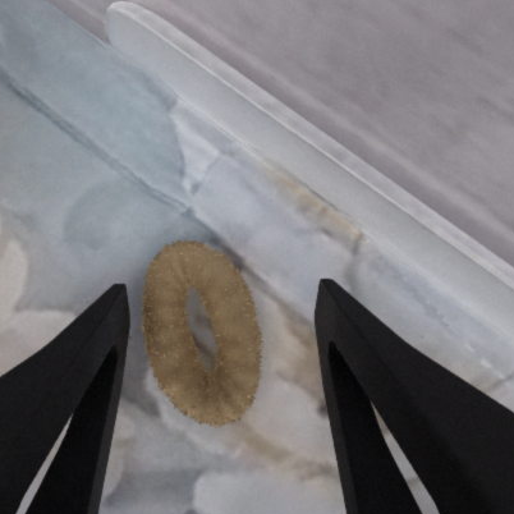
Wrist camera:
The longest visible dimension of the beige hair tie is 4.7cm.
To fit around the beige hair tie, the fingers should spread 3.0cm.
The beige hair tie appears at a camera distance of 11.1cm.
